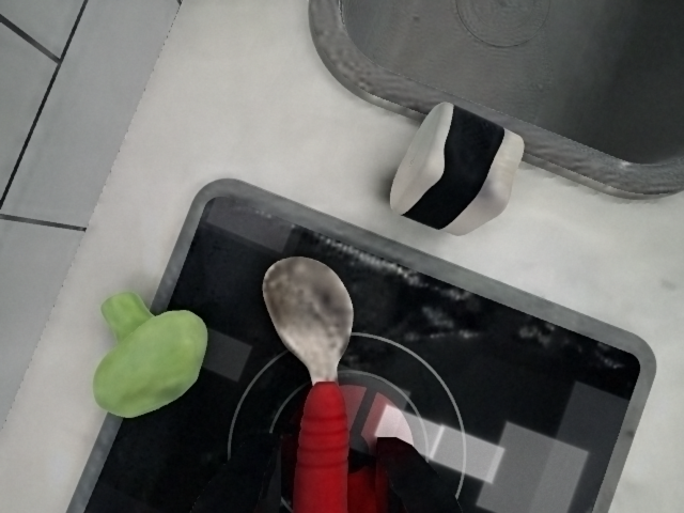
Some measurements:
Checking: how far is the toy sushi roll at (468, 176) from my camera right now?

I'd say 10 centimetres.

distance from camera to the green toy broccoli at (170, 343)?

It's about 10 centimetres away.

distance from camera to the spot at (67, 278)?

About 13 centimetres.

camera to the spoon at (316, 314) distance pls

It's roughly 13 centimetres from the lens.

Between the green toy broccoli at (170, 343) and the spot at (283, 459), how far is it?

6 centimetres

